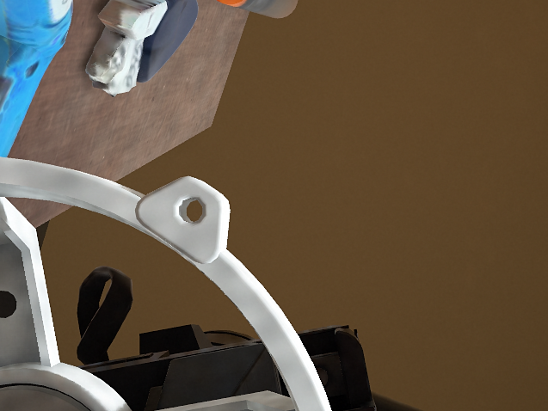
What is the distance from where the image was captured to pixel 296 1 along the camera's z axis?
145.0 centimetres

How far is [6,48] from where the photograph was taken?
0.494 m

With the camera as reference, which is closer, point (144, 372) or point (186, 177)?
point (186, 177)

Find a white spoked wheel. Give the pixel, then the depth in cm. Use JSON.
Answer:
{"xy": [26, 364], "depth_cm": 13.1}

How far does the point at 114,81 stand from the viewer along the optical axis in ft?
2.536

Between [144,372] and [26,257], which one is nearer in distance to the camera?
[26,257]

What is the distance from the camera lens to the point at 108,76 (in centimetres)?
75.7

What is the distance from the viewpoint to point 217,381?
180 mm

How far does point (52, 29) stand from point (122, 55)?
10.72 inches

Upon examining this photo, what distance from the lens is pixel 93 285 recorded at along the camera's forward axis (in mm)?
269

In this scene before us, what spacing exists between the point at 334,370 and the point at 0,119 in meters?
0.343

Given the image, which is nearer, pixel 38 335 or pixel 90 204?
pixel 90 204

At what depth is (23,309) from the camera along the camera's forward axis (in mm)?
134

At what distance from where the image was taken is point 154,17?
0.771 m

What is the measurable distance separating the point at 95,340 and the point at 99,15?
0.528m

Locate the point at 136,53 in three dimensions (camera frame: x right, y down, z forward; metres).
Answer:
(-0.116, -0.128, 0.788)

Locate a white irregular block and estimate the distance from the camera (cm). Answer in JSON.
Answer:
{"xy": [119, 41], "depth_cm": 75.2}

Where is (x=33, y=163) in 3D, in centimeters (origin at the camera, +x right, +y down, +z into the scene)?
(-2.8, -0.5, 10.7)
